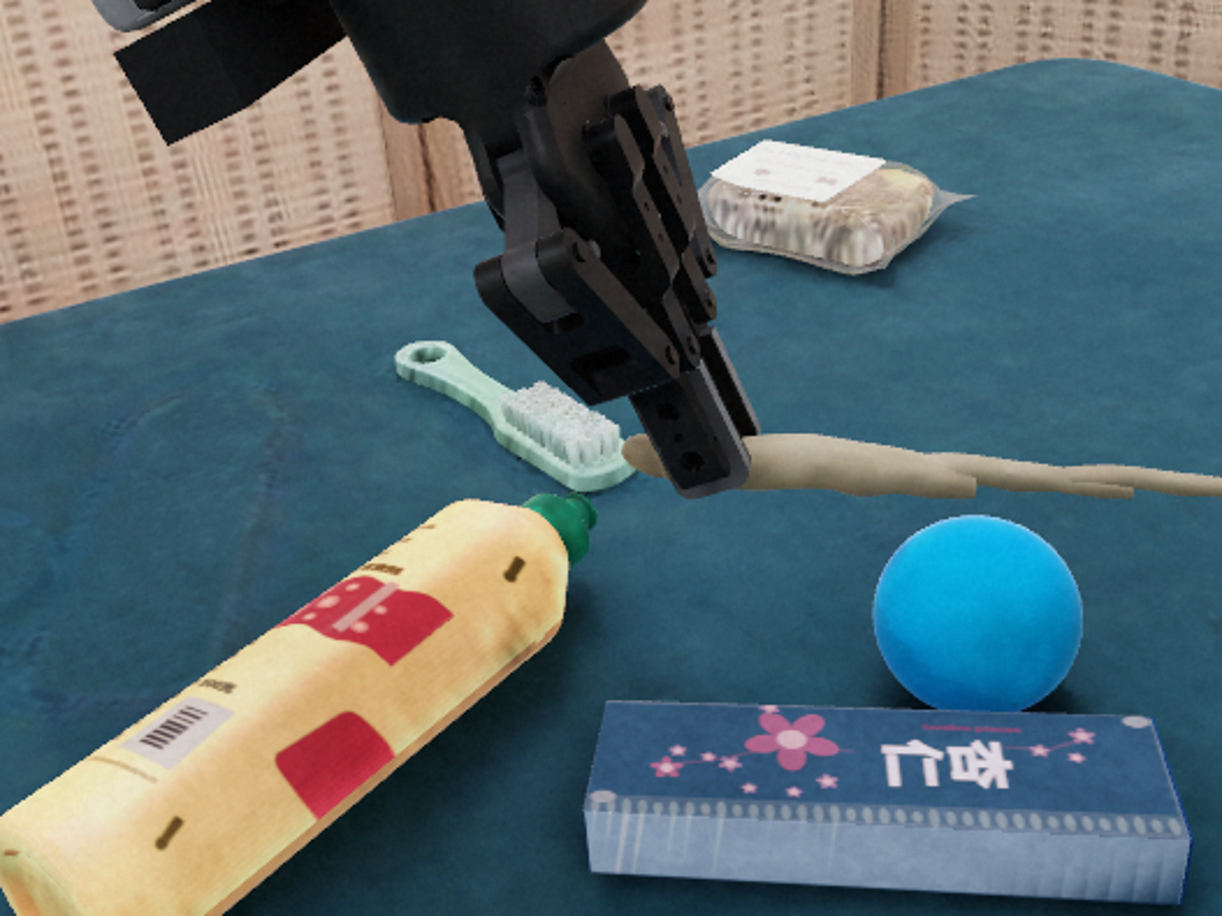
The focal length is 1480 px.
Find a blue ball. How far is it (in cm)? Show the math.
Position in the image: (947, 601)
Opposite edges: (874, 613), (1082, 613)
Size in pixels = 1082 - 874 = 208 px
True size: about 6.1 cm
Depth = focal length * true size / size in pixels = 1480 * 6.1 / 208 = 43.4 cm
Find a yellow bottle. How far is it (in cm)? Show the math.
Position in the image: (353, 652)
Opposite edges: (230, 658), (352, 804)
Size in pixels = sqrt((352 - 230)^2 + (804 - 658)^2) = 190 px
True size: about 5.6 cm
Depth = focal length * true size / size in pixels = 1480 * 5.6 / 190 = 43.6 cm
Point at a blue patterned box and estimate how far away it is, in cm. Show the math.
Position in the image: (1095, 835)
Opposite edges: (589, 779), (1184, 812)
Size in pixels = sqrt((1184 - 589)^2 + (812 - 779)^2) = 596 px
True size: about 16.0 cm
Depth = focal length * true size / size in pixels = 1480 * 16.0 / 596 = 39.7 cm
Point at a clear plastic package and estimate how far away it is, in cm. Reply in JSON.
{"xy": [764, 200], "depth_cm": 78.9}
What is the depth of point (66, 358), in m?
0.77
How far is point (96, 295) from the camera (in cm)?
106.2
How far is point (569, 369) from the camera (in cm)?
36.5
